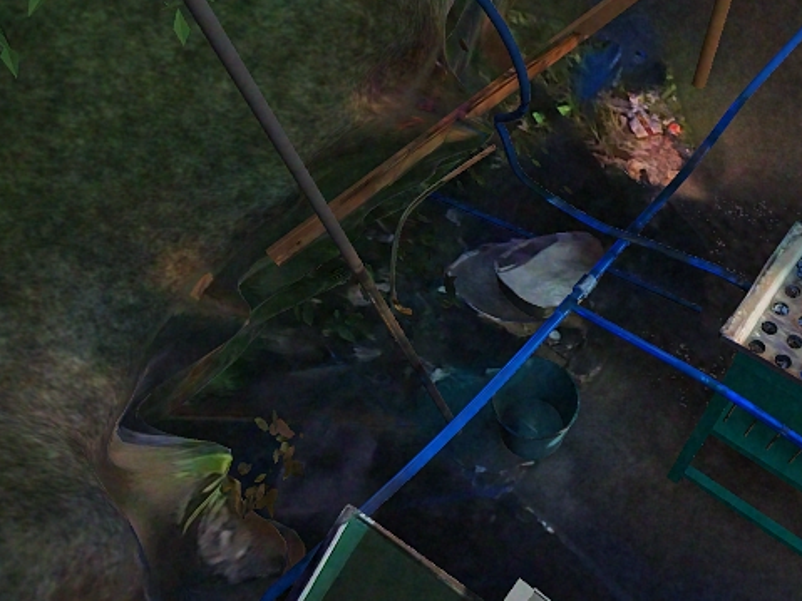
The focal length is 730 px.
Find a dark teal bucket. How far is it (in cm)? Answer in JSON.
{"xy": [548, 395], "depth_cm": 232.7}
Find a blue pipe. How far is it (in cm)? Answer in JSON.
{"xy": [431, 451], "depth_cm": 159.6}
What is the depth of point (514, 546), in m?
2.114
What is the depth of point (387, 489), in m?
1.566
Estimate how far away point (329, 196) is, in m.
1.872
